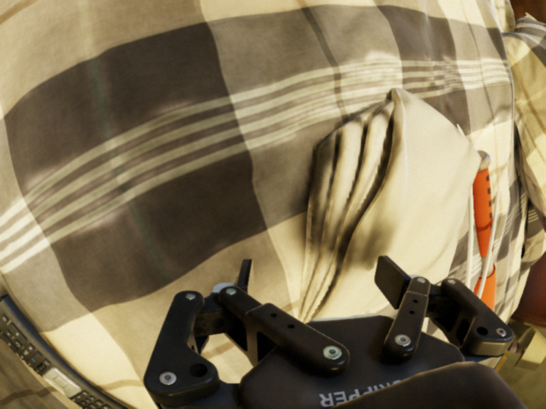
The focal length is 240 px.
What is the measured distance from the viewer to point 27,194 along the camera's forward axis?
0.306ft

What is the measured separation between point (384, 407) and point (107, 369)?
0.223m

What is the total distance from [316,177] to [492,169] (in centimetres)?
33.7

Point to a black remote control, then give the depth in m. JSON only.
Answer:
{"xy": [79, 389], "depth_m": 0.117}

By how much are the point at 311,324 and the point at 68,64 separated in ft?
0.644

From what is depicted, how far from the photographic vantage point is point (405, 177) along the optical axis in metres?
0.145

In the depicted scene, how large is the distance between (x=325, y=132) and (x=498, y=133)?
1.101ft

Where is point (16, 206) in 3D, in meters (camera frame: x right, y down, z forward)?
(-0.171, 0.001, 0.091)

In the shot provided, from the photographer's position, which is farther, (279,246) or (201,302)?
(279,246)

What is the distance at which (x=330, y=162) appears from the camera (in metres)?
0.154

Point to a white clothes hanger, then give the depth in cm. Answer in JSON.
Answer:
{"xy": [470, 241], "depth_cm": 21.7}

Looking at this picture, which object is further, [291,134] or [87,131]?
[291,134]

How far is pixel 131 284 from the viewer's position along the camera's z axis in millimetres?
130

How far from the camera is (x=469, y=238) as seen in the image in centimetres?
21.9

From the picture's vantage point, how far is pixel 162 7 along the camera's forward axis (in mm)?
107

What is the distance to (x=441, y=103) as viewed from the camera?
0.678ft

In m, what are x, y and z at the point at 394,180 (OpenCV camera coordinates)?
(0.076, -0.015, 0.135)

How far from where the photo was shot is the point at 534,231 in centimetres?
38.5

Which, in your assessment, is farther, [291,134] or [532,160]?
[532,160]
